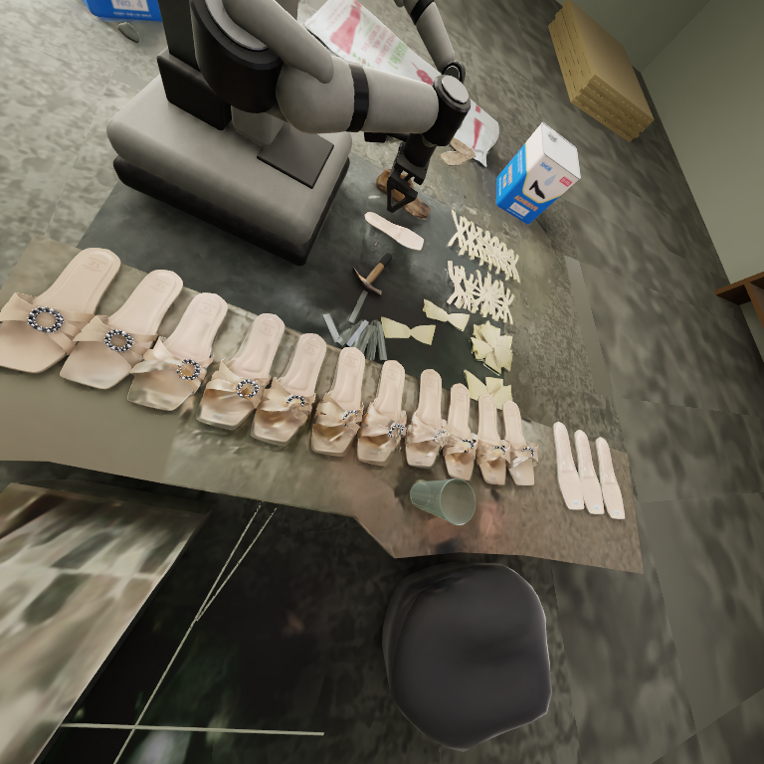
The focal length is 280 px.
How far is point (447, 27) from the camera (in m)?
1.730
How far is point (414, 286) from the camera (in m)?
1.052
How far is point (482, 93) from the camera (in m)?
1.676
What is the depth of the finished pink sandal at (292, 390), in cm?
59.6
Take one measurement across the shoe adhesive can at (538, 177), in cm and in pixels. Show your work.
Real size ≈ 30.0 cm
Edge pixels: (513, 157), (560, 195)
Size in the image = √((560 - 513)² + (195 - 157)²) = 60 px
